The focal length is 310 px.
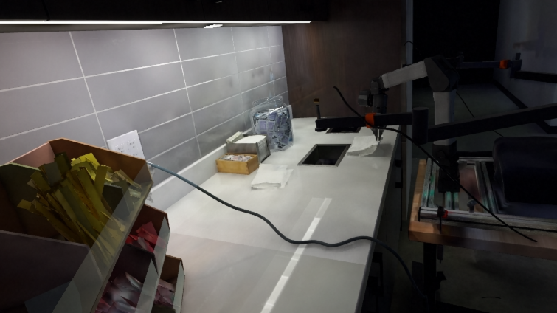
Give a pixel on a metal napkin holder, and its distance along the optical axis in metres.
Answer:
[248,150], 1.424 metres

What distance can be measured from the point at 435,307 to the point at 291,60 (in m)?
1.631

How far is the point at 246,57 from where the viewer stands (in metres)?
1.648

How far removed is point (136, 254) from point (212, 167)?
85.5 cm

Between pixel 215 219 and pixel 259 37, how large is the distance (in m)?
1.166

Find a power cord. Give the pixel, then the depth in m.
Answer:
[373, 240], 0.794 m

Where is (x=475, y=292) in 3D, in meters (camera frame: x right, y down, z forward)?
(1.047, 0.723, 1.625)

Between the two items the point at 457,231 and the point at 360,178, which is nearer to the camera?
the point at 457,231

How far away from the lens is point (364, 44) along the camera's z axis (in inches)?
72.92

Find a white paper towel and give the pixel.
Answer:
[369, 144]

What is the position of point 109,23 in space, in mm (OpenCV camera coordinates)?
(-446, -350, 804)

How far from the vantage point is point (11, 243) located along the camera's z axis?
1.099 ft

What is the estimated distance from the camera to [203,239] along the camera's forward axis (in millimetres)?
922

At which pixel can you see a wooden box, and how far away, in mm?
(237, 167), 1359 mm

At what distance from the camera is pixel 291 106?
86.22 inches

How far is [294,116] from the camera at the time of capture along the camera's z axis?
2216 millimetres

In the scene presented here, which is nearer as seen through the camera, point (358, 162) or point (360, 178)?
point (360, 178)

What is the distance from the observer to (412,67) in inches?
43.84

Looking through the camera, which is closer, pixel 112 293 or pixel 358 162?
pixel 112 293

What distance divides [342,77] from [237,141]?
899 millimetres

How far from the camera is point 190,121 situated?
1.275 meters
